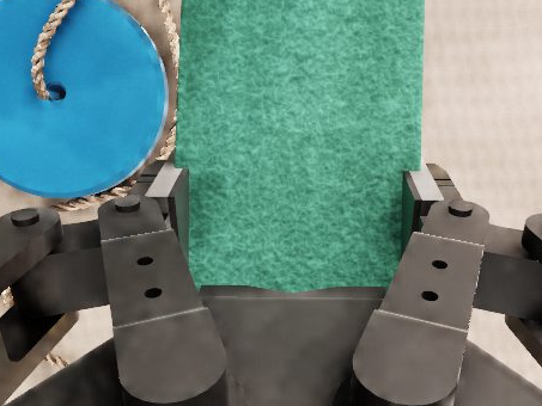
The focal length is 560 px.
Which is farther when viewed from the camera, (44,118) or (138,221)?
(44,118)

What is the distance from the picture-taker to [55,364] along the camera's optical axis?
0.302 metres

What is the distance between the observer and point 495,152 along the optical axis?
287 millimetres

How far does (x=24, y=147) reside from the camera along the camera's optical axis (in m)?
0.284

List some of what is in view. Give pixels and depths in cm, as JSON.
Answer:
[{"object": "blue disc", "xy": [30, 158], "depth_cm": 28.4}]

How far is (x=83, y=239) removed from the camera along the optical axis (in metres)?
0.115

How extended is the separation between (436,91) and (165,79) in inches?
5.49

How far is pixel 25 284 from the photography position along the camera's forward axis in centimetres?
11.2

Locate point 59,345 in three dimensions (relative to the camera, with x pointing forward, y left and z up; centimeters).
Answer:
(30.6, 11.2, -7.6)

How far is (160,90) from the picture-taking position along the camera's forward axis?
280mm

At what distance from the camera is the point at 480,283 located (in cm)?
11.1

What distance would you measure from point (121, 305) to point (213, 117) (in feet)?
0.221

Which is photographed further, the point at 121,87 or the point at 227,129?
the point at 121,87

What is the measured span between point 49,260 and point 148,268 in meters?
0.034

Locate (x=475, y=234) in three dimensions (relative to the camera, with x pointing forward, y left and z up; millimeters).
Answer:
(104, -39, -6)

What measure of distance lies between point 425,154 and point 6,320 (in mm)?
225

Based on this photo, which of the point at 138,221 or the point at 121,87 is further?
the point at 121,87

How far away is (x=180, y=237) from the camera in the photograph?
0.129 m
